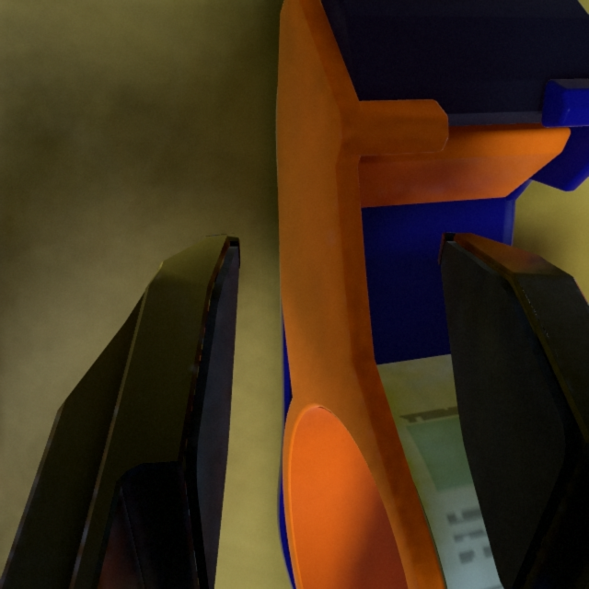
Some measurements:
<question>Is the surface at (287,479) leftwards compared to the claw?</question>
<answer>Yes.</answer>
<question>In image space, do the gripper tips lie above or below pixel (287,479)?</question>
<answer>The gripper tips appear above pixel (287,479) in the 2D image.</answer>
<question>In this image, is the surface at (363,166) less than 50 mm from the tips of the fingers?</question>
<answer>Yes.</answer>
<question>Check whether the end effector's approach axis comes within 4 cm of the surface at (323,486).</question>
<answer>No.</answer>
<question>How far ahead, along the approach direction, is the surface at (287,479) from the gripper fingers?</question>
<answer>9 mm in the pointing direction.</answer>
